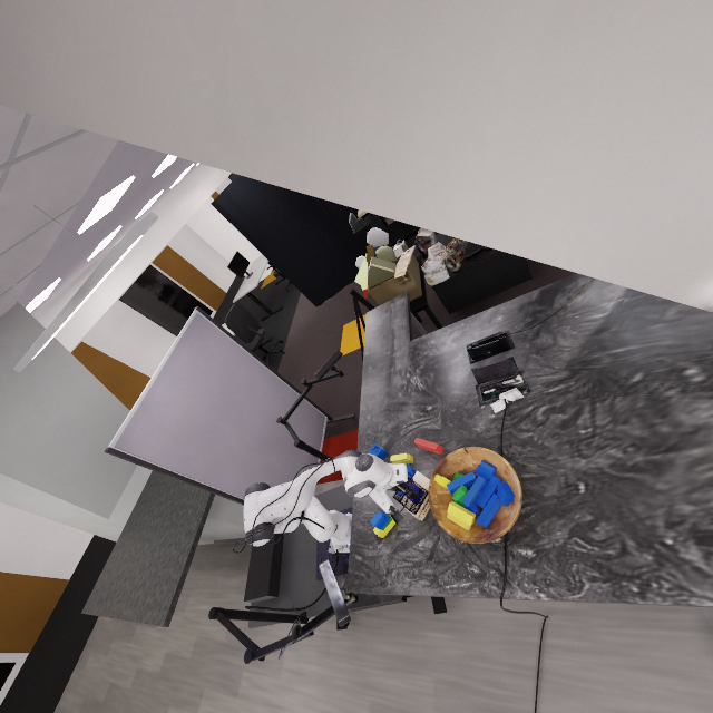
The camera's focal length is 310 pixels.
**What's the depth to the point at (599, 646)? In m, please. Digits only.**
1.46

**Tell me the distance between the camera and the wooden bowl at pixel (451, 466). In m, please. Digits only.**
1.32

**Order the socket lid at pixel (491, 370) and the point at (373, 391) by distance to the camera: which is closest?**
socket lid at pixel (491, 370)

